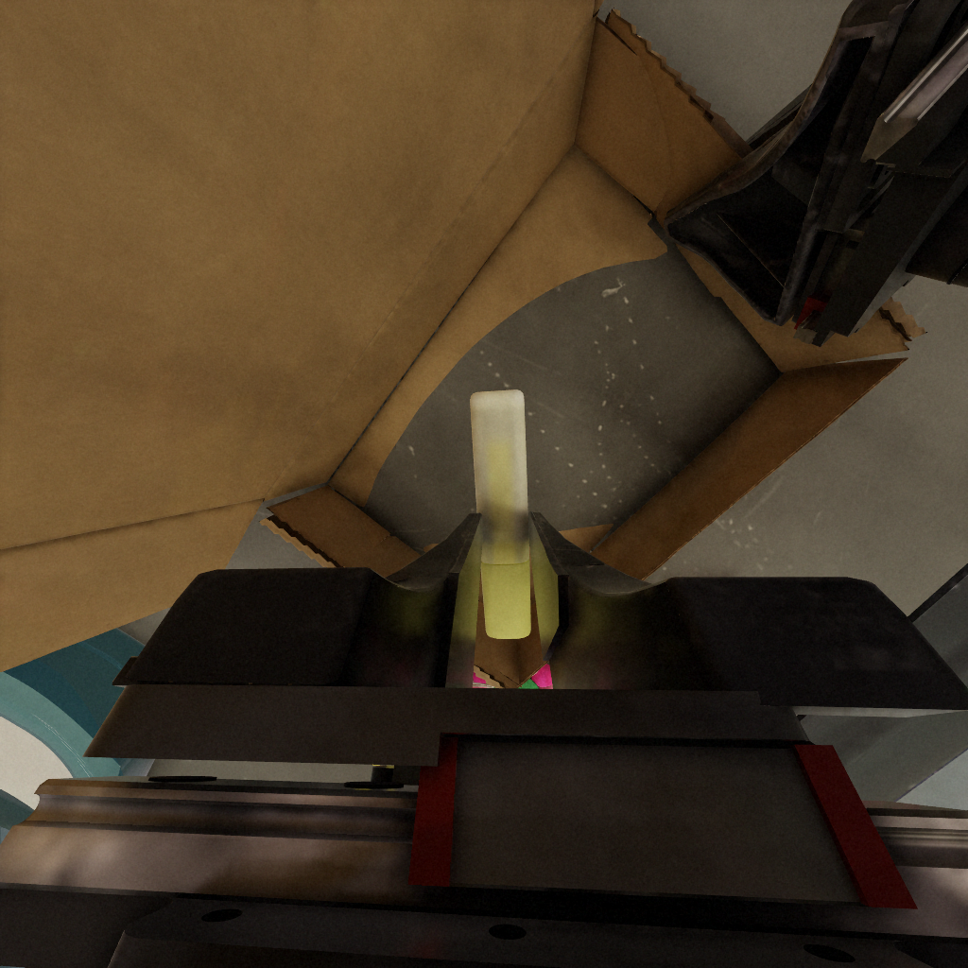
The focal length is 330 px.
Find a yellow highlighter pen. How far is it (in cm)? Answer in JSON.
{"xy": [500, 445], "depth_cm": 13.5}
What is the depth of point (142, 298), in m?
0.078
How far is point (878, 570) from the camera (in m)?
0.231
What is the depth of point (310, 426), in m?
0.165
